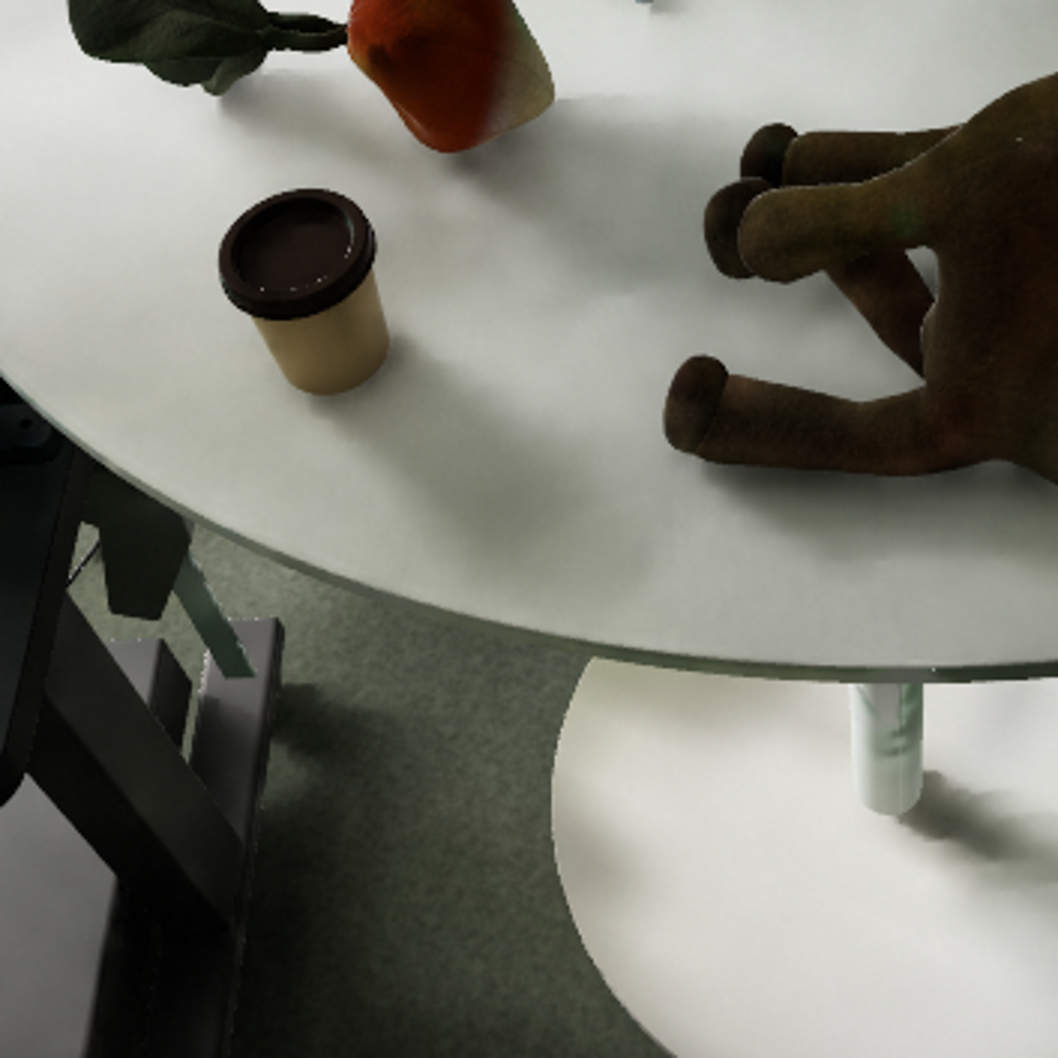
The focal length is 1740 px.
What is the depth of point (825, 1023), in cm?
144.6
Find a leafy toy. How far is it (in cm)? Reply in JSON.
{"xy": [406, 25], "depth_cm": 59.3}
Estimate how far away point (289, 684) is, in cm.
176.2
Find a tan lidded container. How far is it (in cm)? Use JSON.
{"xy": [346, 352], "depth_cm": 57.0}
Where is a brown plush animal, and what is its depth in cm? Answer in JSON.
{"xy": [1014, 223], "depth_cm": 46.4}
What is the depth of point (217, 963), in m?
1.477
